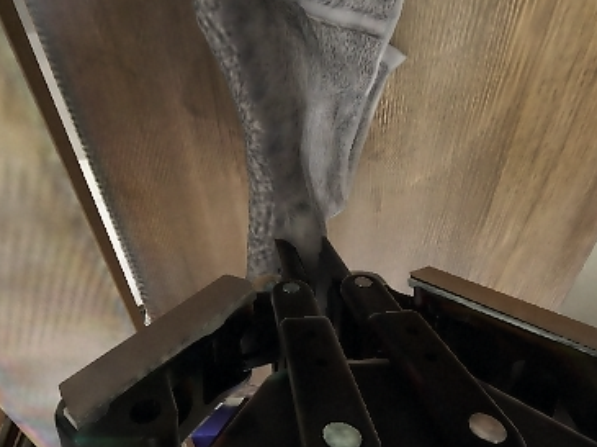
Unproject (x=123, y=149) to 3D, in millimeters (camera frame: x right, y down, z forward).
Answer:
(-144, -61, 318)

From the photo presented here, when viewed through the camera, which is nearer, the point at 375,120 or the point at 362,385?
the point at 362,385

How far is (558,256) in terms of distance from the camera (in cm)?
45.2

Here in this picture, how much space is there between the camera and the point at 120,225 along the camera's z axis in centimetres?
36.5

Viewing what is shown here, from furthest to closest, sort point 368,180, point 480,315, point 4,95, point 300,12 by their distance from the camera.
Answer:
point 368,180 → point 300,12 → point 4,95 → point 480,315

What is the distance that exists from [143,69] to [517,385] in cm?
27.8

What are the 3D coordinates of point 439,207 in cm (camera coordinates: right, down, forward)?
(11.9, -1.6, 39.6)

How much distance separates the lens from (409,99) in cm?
32.6

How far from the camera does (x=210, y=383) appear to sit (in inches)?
4.53

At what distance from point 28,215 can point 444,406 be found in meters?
0.207

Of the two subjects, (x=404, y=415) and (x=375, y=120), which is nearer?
(x=404, y=415)

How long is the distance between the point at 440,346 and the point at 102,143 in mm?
301

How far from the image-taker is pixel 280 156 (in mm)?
162

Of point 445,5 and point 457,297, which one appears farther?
point 445,5

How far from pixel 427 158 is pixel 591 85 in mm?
116

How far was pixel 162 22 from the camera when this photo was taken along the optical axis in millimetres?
264

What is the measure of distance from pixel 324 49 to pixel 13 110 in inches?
6.55

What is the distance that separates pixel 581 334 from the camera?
10.6cm

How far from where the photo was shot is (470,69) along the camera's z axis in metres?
0.318

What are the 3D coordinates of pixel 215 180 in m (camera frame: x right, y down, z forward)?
(-0.074, -0.037, 0.348)

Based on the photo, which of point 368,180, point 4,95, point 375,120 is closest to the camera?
point 4,95

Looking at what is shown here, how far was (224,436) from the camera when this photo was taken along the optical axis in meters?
0.077

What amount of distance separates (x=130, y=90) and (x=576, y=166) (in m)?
0.363
